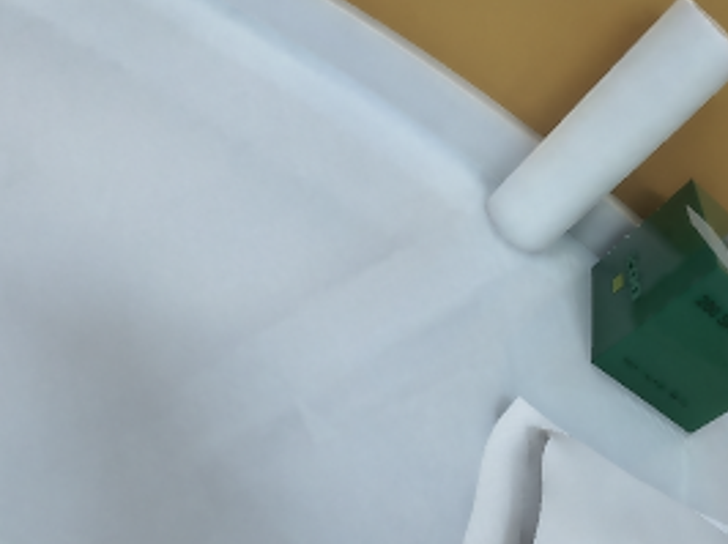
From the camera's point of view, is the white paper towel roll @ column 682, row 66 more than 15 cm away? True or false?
true
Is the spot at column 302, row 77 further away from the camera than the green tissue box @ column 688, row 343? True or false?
true
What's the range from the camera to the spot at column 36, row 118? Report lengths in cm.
about 30.9 cm
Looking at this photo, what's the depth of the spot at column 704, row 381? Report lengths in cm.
about 39.6 cm
